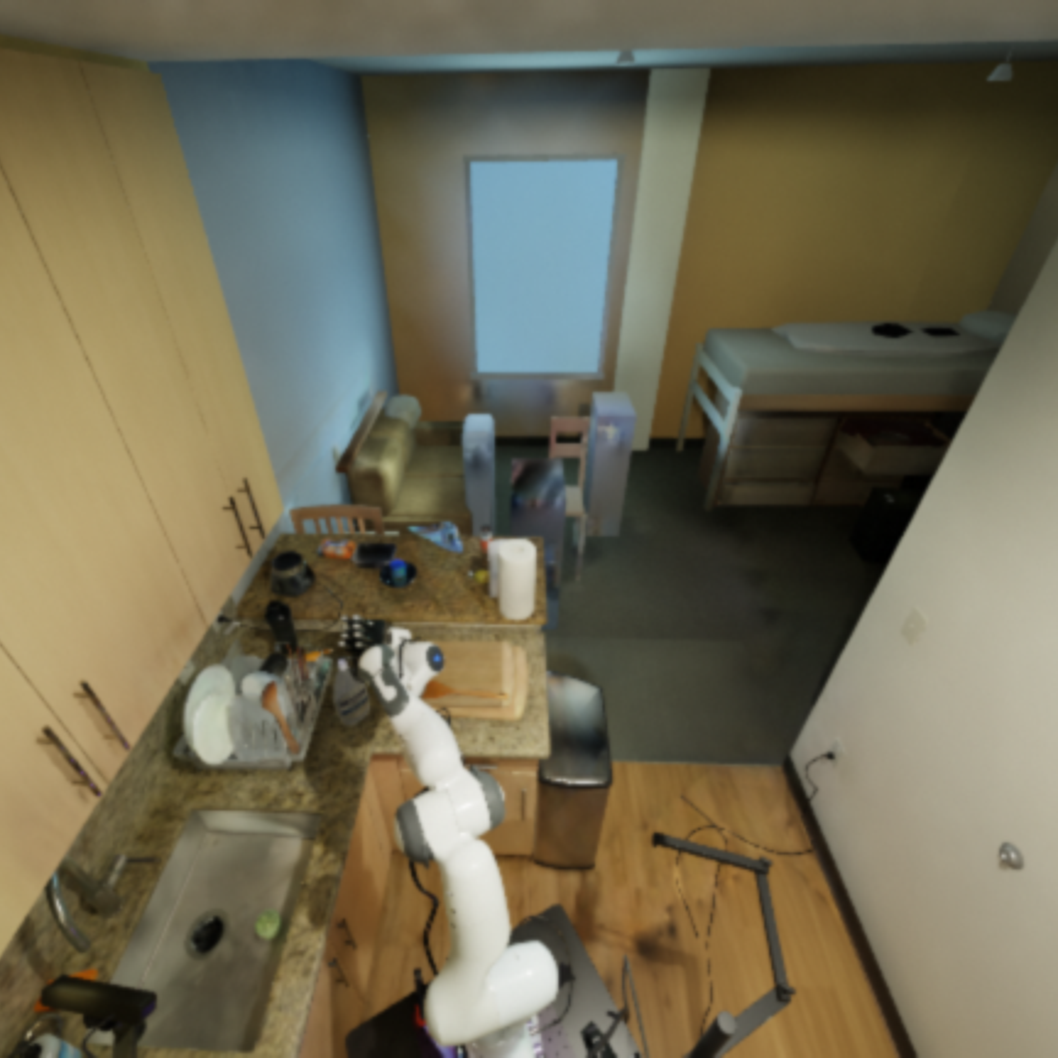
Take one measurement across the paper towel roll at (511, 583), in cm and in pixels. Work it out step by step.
True span: about 30.7 cm
Opposite edges: (511, 538), (511, 619)
Span in the image = 619 - 538 = 81 px
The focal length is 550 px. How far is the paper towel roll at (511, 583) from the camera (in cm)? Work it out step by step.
Distance = focal length * true span / span in the image = 550 * 30.7 / 81 = 208.5 cm
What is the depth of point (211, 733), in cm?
164.8
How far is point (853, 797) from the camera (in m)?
2.05
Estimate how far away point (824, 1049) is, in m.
1.80
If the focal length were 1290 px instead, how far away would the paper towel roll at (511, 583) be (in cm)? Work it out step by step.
Distance = focal length * true span / span in the image = 1290 * 30.7 / 81 = 488.9 cm
